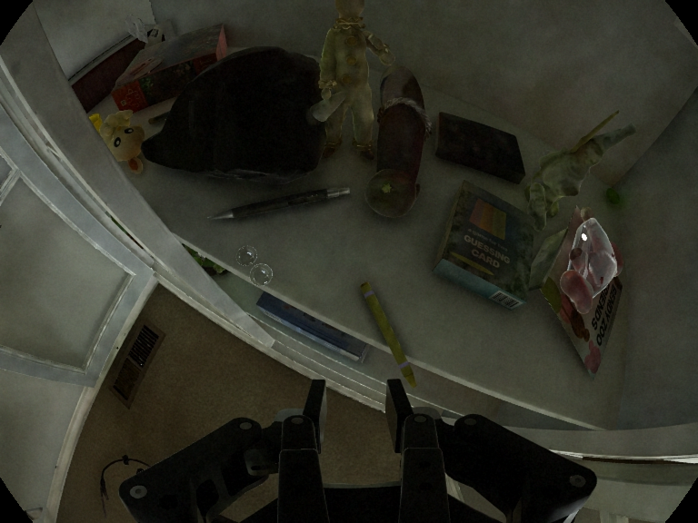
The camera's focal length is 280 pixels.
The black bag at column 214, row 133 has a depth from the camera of 21.4cm.
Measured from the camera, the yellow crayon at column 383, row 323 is 21.1cm away.
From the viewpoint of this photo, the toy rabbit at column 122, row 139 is 25.1cm away.
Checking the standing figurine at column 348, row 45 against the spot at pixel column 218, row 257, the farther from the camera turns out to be the spot at pixel column 218, row 257.
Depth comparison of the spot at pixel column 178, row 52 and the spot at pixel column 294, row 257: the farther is the spot at pixel column 178, row 52.
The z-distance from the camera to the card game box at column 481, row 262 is 21.7cm.
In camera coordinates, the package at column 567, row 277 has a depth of 20.1cm.
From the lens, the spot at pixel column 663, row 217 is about 20.1cm away.
